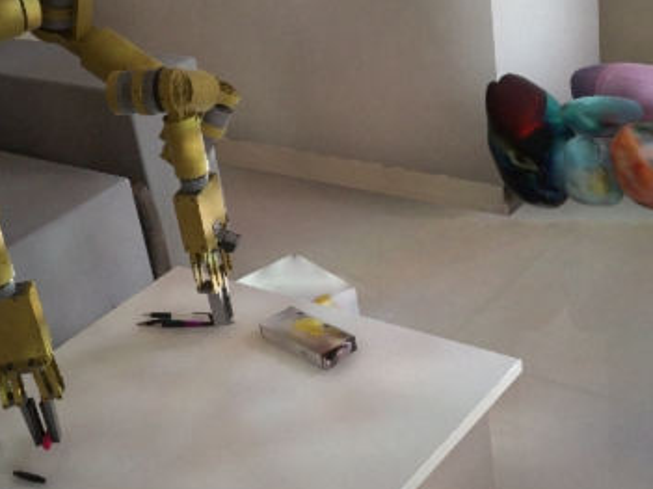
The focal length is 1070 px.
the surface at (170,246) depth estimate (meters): 2.4
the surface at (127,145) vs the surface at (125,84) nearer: surface at (125,84)
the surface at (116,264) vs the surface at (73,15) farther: surface at (116,264)
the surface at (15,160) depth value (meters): 2.5
